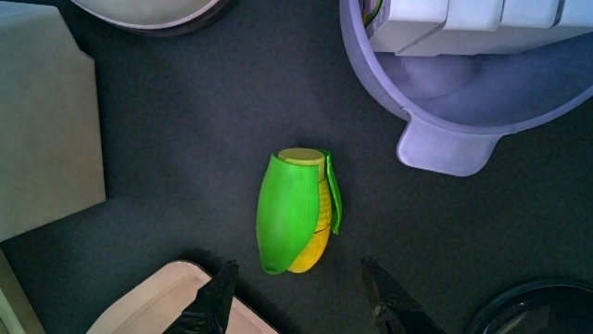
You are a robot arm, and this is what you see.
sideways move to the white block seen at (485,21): 2.7in to the right
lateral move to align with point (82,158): 4.9in to the left
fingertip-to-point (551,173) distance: 7.1in
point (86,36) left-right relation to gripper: left
